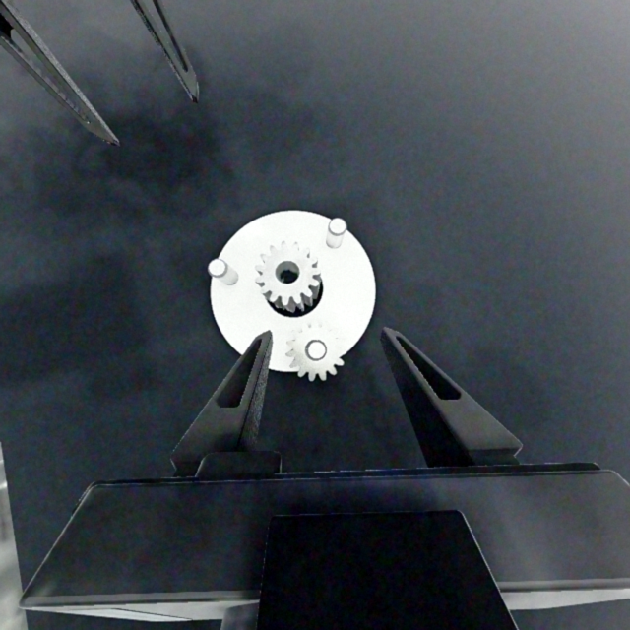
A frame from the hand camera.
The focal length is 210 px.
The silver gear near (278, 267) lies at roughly thirteen centimetres from the camera.
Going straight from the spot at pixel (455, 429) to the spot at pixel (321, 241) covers sixteen centimetres.
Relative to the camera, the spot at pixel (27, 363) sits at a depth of seventeen centimetres.
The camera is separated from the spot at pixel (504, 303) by eighteen centimetres.
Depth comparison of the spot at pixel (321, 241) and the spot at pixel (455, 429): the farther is the spot at pixel (321, 241).
